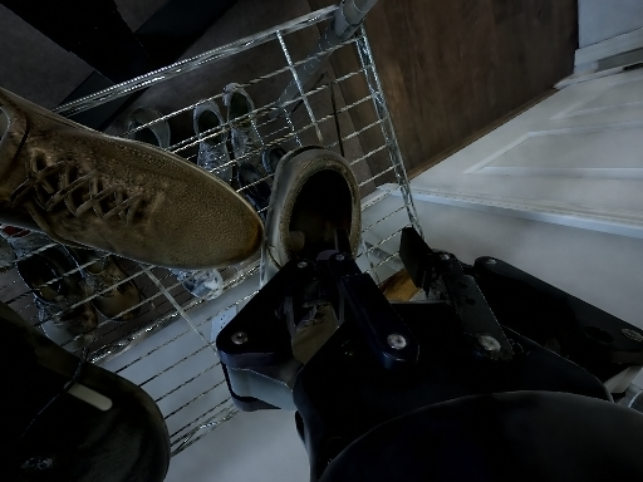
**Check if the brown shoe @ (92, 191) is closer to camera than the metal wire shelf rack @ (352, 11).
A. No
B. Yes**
B. Yes

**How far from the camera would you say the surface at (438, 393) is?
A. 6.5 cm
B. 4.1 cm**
A. 6.5 cm

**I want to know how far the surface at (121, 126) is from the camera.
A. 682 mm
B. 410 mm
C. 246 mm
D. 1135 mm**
A. 682 mm

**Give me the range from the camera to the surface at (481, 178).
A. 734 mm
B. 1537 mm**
A. 734 mm

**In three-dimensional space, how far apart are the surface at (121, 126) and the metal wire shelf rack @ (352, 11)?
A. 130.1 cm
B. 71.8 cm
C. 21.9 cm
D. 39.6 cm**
B. 71.8 cm

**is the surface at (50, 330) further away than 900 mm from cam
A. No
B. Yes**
A. No

